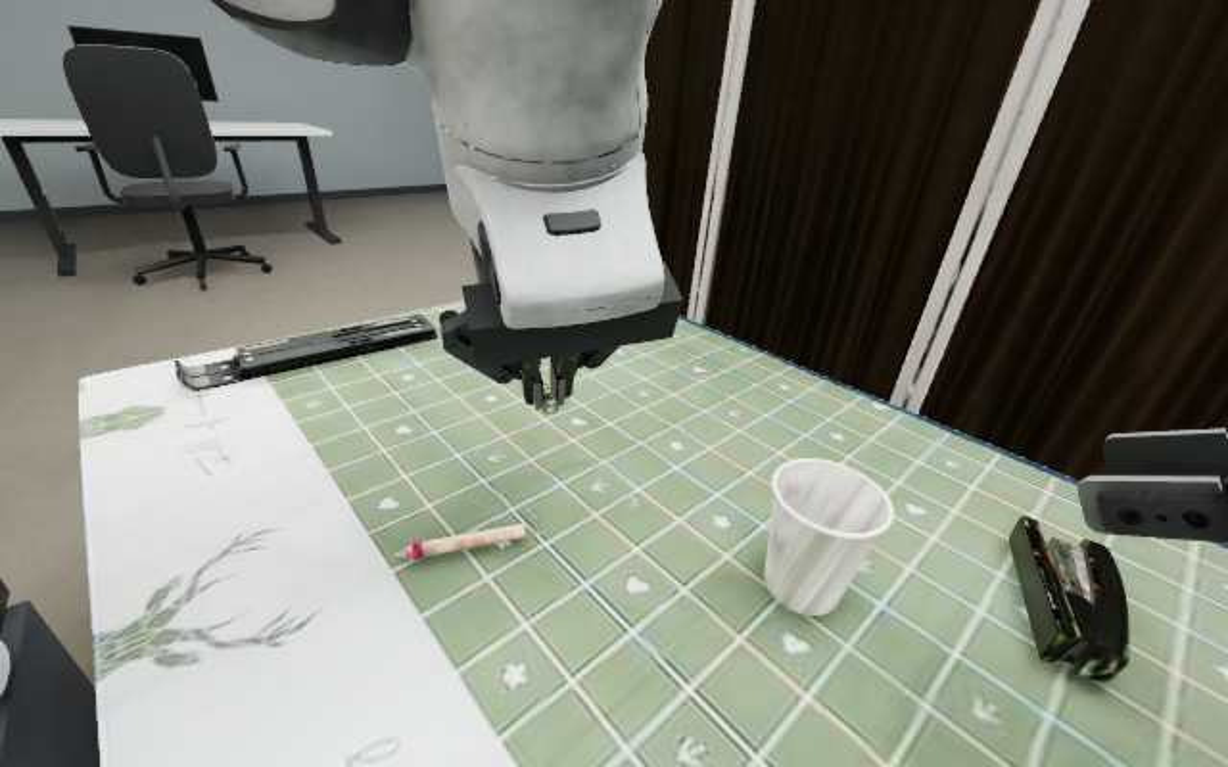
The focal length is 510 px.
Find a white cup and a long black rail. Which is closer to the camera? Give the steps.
White cup: pixel (812, 570), depth ≈ 32.3 cm
Long black rail: pixel (246, 355), depth ≈ 59.4 cm
Depths: 32.3 < 59.4
Closer: white cup
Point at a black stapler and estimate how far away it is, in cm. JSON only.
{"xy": [1054, 593], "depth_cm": 33.8}
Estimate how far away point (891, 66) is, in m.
0.822
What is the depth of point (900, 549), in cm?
40.5
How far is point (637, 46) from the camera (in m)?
0.179
